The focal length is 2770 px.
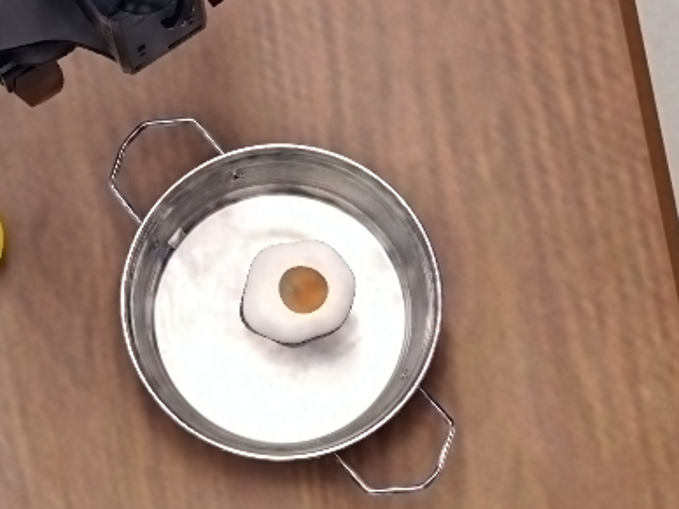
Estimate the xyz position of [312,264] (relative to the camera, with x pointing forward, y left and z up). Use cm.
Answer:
(86.7, 0.8, -0.3)

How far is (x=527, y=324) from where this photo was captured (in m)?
0.91

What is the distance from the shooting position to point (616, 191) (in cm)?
91.7

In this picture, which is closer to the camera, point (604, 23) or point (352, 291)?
point (352, 291)

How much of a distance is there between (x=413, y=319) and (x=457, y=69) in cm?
8.7

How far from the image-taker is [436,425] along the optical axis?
899mm

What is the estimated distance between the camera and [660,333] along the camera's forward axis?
908 millimetres

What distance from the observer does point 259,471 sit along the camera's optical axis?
89.3 centimetres

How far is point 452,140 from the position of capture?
91.7cm

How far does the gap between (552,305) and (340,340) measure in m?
0.07

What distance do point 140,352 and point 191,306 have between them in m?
0.04

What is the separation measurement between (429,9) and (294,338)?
0.430 ft

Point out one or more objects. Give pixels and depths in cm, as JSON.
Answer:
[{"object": "black white cylinder", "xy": [287, 285], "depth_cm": 86.7}, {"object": "silver pot", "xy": [172, 292], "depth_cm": 90.1}]

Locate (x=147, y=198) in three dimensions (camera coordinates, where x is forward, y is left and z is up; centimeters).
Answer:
(90.8, 6.3, 1.8)

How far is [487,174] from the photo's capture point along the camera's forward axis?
91.6 centimetres

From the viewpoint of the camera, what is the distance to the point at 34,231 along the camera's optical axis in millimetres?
904
